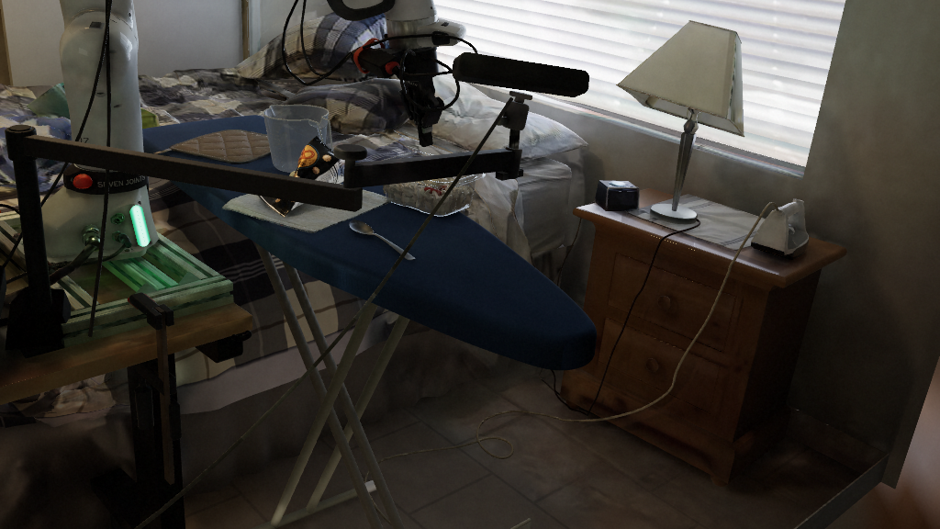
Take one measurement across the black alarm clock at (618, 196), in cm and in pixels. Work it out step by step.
Actual span ≈ 12.6 cm
Endpoints: (595, 196), (639, 196)
Span in pixels = 639 - 595 = 44 px
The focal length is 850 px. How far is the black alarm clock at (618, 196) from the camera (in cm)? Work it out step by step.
Depth = focal length × actual span / span in pixels = 850 × 12.6 / 44 = 243.4 cm
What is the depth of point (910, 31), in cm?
216.0
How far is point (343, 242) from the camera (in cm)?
142.0
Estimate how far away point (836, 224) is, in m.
2.406
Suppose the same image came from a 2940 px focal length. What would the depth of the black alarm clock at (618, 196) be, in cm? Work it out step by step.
Depth = focal length × actual span / span in pixels = 2940 × 12.6 / 44 = 841.9 cm
